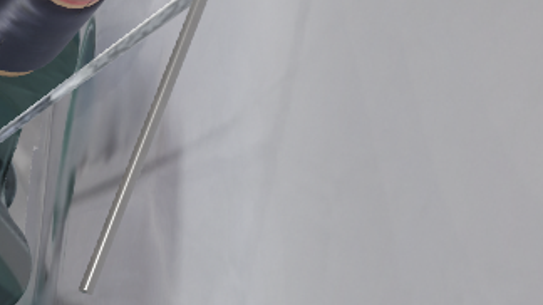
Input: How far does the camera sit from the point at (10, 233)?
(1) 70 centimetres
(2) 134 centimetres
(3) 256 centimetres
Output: (1)
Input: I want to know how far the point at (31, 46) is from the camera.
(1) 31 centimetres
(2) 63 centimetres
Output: (2)
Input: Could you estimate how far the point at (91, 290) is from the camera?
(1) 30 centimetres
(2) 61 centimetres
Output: (1)
